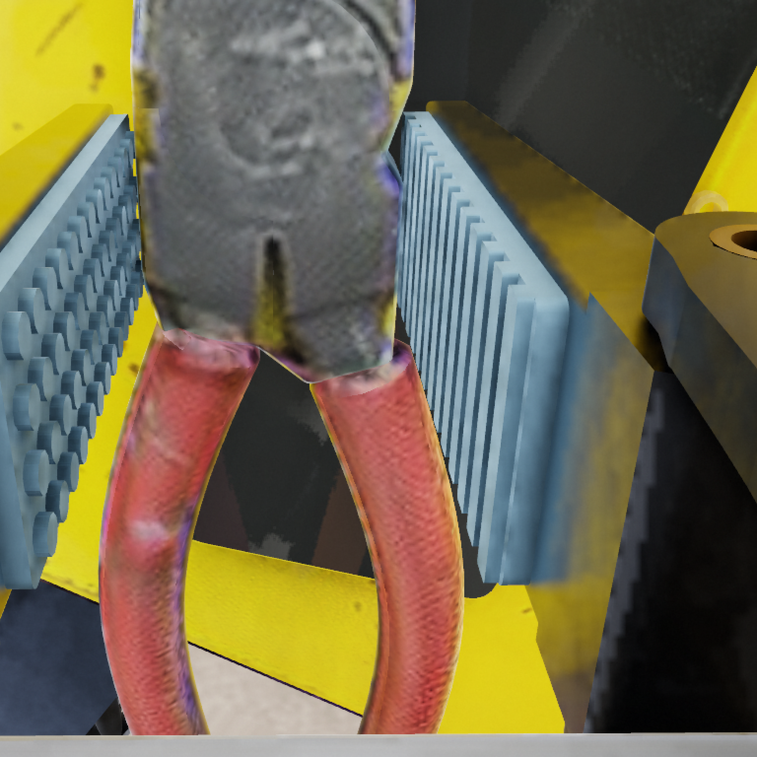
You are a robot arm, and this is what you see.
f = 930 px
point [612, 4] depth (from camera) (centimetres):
14.1
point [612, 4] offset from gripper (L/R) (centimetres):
5.2 right
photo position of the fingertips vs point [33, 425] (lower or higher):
higher
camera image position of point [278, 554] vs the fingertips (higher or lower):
lower
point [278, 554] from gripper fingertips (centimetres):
9.4
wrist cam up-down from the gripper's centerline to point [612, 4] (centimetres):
1.9 up
